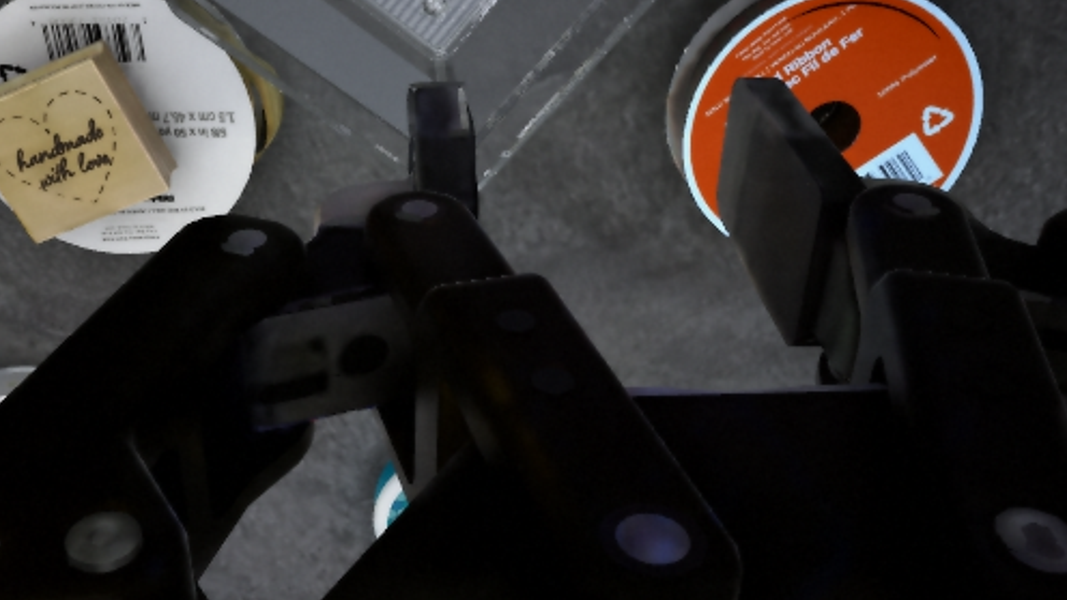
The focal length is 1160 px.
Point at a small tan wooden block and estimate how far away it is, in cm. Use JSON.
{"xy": [54, 134], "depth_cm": 36.6}
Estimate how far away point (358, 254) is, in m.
0.129
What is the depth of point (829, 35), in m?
0.374
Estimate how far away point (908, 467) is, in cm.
8.9
